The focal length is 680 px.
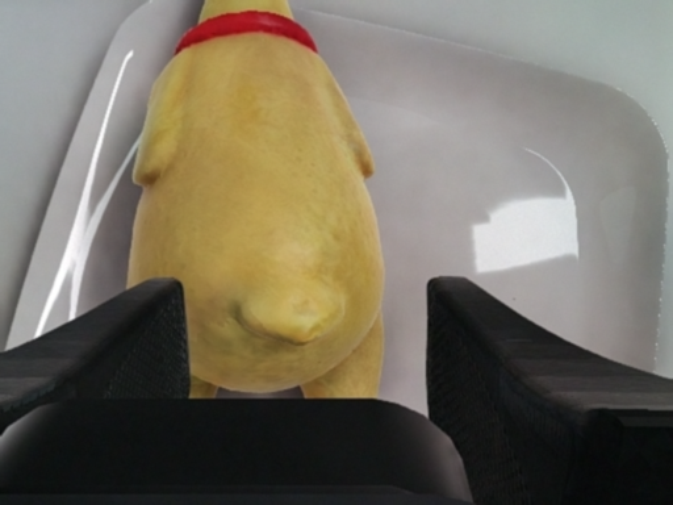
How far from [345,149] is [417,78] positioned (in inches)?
3.20

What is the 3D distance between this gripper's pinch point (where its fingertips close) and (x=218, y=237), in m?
0.072

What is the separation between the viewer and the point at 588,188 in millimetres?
283

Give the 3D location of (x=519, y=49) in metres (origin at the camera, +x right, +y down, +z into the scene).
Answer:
(0.083, -0.091, 0.304)

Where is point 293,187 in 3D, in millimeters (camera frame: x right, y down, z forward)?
(-12, -19, 197)

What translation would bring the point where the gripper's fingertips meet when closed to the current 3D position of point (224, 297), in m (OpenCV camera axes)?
(-0.026, -0.001, 0.062)

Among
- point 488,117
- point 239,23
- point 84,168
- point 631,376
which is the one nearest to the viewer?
point 631,376

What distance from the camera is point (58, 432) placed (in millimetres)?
27

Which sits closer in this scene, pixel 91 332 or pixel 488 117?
pixel 91 332

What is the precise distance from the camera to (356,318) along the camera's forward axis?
0.661 feet

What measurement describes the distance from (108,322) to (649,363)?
23.0 cm

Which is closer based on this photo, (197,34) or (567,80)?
(197,34)

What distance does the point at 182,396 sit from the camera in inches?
4.64

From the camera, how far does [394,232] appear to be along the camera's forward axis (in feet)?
0.906

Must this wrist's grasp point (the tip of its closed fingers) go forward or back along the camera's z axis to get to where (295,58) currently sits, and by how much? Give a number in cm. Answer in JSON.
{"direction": "forward", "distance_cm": 10.4}

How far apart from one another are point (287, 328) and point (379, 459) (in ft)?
0.508

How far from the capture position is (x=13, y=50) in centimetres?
28.5

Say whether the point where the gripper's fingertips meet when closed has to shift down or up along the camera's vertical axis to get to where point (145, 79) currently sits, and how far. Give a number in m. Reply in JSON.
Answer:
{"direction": "up", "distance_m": 0.083}

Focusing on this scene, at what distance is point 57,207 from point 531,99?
7.68 inches

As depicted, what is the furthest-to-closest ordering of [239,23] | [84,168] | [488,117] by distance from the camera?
[488,117] > [84,168] > [239,23]

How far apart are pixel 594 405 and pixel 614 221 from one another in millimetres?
242

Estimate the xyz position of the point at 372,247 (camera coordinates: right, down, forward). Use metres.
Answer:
(0.011, -0.001, 0.209)

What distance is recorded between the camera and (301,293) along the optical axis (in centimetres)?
18.3

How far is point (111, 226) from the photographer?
26.5 cm

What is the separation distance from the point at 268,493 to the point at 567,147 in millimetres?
285

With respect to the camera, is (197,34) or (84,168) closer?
(197,34)

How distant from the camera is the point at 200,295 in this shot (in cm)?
18.7
